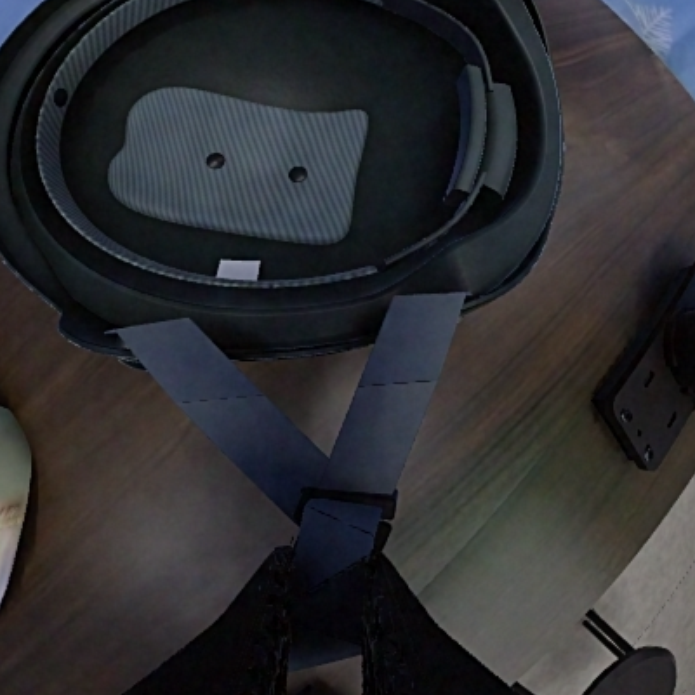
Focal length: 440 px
The camera's distance to the black helmet at pixel <188, 148> comes out to 228 mm.
Looking at the spot at pixel <261, 231> and the spot at pixel <574, 266>, what sits nearer the lens is the spot at pixel <261, 231>.
In camera coordinates, the spot at pixel <284, 251> has a depth of 228 mm.
